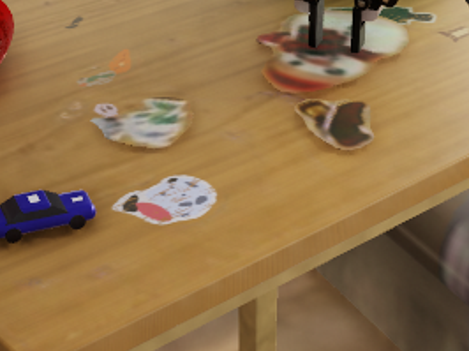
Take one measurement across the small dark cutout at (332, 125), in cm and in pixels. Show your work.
Actual size ≈ 4.4 cm
Opposite edges: (306, 125), (369, 125)
Apparent size = 369 − 306 = 63 px
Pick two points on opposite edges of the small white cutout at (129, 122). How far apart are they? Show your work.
Actual size ≈ 6.7 cm
Opposite edges: (93, 122), (192, 122)
Apparent size = 192 − 93 = 99 px
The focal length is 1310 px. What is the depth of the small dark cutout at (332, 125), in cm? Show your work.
Depth = focal length × actual size ÷ apparent size = 1310 × 4.4 ÷ 63 = 91.5 cm
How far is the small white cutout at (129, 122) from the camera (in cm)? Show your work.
Depth = focal length × actual size ÷ apparent size = 1310 × 6.7 ÷ 99 = 88.7 cm
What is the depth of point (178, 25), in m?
1.041
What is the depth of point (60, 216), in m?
0.793
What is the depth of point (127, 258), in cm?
78.1
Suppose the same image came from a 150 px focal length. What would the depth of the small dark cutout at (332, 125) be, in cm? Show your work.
Depth = focal length × actual size ÷ apparent size = 150 × 4.4 ÷ 63 = 10.5 cm
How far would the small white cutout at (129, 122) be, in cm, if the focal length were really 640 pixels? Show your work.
Depth = focal length × actual size ÷ apparent size = 640 × 6.7 ÷ 99 = 43.3 cm
